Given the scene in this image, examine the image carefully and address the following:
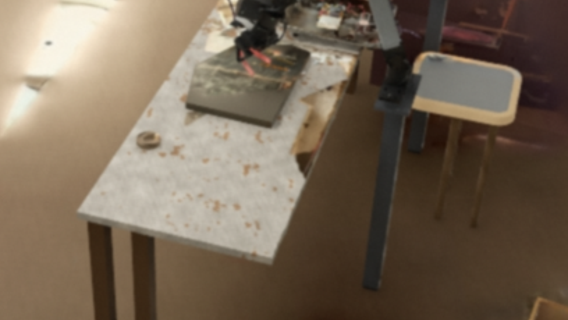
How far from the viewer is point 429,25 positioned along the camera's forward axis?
3.890 meters

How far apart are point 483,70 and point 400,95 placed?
32.21 inches

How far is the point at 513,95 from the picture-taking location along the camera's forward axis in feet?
12.075

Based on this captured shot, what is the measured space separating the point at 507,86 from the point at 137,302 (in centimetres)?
159.4

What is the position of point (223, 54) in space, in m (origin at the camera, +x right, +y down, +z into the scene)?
(-0.185, -0.322, 3.253)

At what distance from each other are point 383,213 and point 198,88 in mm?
756

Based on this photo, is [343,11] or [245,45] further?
[343,11]

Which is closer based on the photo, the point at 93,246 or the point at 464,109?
the point at 93,246

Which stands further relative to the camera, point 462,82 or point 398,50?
point 462,82

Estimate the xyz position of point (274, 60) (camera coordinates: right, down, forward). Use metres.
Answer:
(-0.028, -0.303, 3.242)

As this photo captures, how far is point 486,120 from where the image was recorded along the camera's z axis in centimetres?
359.5

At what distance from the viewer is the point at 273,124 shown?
3.012 meters

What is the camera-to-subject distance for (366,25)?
11.156 feet

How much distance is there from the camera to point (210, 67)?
3193mm

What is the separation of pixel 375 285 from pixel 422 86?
27.70 inches

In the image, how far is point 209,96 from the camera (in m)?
3.068

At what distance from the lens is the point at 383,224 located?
11.326 ft
